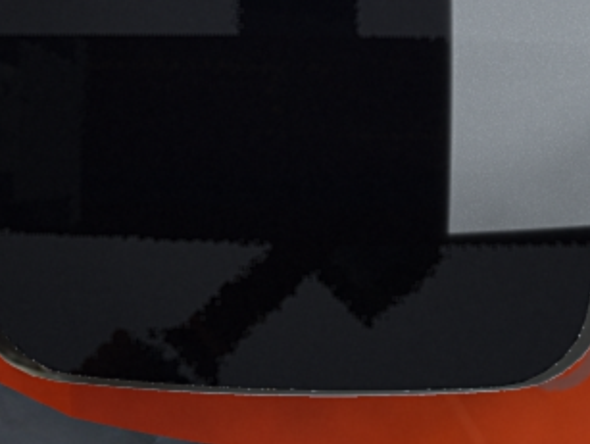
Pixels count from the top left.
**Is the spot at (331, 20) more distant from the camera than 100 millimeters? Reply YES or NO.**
NO.

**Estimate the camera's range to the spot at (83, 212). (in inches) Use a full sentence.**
The depth of the spot at (83, 212) is 2.8 inches.

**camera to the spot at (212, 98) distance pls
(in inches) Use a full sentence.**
The z-distance from the camera to the spot at (212, 98) is 2.6 inches.

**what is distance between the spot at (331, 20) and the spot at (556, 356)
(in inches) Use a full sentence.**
The spot at (331, 20) and the spot at (556, 356) are 1.9 inches apart.

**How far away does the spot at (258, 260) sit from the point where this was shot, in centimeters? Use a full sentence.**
The spot at (258, 260) appears at a camera distance of 7.2 centimeters.

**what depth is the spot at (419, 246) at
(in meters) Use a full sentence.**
Along the camera's viewing axis, the spot at (419, 246) is 0.071 meters out.

